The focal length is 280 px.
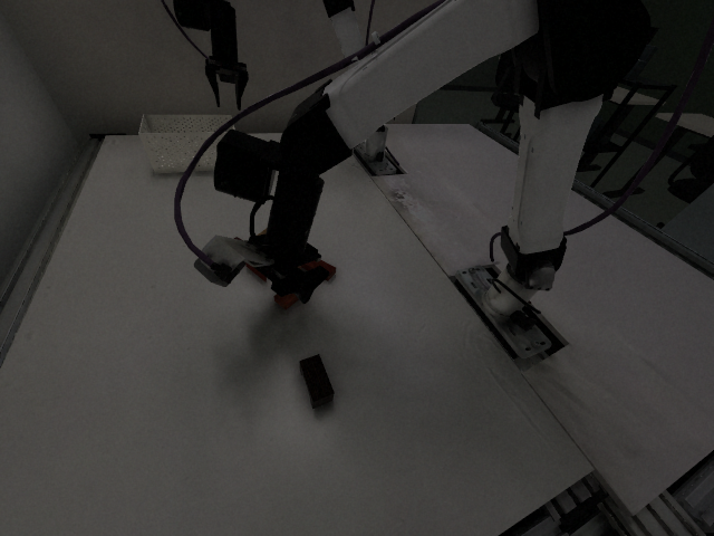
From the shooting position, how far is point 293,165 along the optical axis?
0.287 meters

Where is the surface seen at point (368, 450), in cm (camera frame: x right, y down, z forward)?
(1.5, 23.0, 35.1)

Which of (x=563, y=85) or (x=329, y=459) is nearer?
(x=563, y=85)

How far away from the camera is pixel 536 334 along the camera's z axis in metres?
0.494

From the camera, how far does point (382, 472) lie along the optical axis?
1.106 feet

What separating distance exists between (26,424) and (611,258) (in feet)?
3.658

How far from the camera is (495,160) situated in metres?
1.048

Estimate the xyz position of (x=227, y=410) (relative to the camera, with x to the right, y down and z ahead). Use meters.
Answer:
(-0.168, 0.184, 0.361)

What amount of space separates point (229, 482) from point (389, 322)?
30.4 centimetres

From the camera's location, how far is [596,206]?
2.937ft

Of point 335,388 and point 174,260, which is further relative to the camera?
point 174,260

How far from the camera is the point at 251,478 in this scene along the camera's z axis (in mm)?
317

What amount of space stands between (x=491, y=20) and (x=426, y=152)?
840 millimetres

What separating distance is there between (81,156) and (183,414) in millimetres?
820

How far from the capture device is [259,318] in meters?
0.460

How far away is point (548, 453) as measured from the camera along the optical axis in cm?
37.6

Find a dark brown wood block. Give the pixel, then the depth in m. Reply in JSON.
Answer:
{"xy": [318, 395], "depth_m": 0.360}

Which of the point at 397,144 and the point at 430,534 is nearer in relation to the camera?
the point at 430,534
